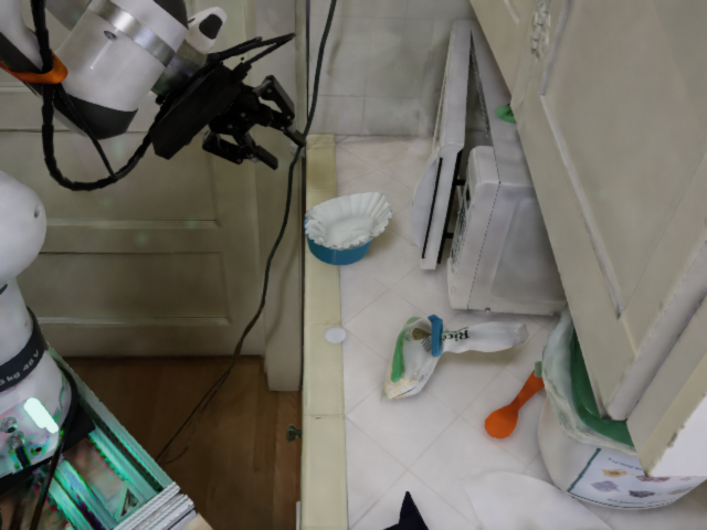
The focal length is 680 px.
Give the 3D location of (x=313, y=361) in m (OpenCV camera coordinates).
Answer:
(-0.057, 0.137, 0.957)

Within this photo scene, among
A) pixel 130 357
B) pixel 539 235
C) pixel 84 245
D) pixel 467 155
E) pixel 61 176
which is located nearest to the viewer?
pixel 61 176

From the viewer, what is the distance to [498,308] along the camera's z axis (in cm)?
101.3

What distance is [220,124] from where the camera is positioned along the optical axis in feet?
2.95

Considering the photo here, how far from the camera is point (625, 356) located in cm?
48.0

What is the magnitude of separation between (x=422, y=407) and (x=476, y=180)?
31.2 centimetres

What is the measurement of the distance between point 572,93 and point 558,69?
0.185 feet

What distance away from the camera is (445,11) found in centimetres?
117.7

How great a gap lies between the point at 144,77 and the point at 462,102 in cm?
46.2

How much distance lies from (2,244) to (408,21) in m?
0.83

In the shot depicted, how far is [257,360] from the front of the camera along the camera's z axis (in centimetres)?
206.2

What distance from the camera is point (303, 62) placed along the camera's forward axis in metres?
1.24

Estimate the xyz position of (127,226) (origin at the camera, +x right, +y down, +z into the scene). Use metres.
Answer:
(-0.558, -0.094, 1.675)

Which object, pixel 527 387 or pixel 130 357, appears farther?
pixel 130 357

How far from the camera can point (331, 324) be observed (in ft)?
3.30

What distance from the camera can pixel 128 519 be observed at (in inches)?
30.78

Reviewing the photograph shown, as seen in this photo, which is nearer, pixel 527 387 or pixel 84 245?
pixel 527 387
